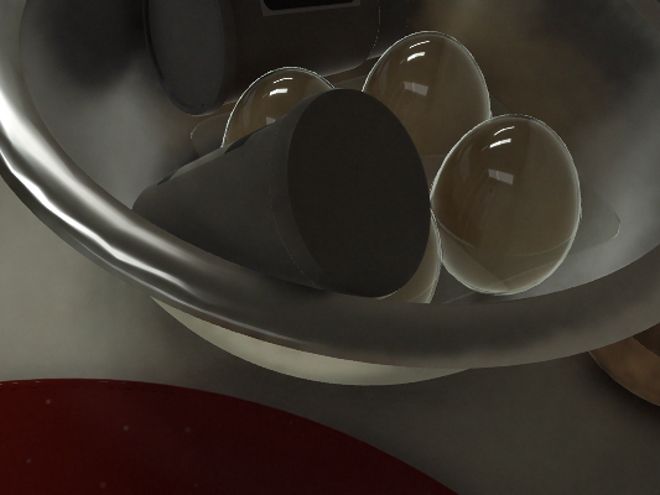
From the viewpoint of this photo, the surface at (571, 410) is 0.25 meters away.
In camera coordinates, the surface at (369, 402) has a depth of 0.24 meters.
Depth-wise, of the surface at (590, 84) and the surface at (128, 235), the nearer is the surface at (128, 235).
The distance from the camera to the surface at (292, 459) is 0.20 meters.
